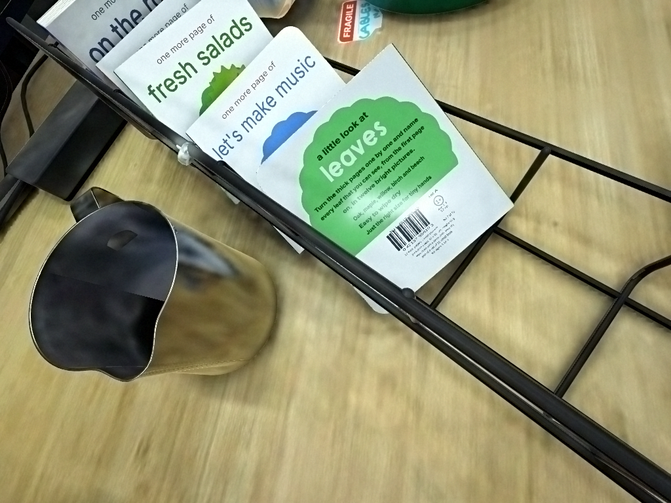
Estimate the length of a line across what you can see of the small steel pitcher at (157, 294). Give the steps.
Actual size ≈ 6.3 cm
Edge pixels: (118, 380), (190, 226)
Apparent size = √((190 − 118)² + (380 − 226)²) = 170 px
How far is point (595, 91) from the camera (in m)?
0.19
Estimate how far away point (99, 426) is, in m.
0.19
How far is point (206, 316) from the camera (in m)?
0.13
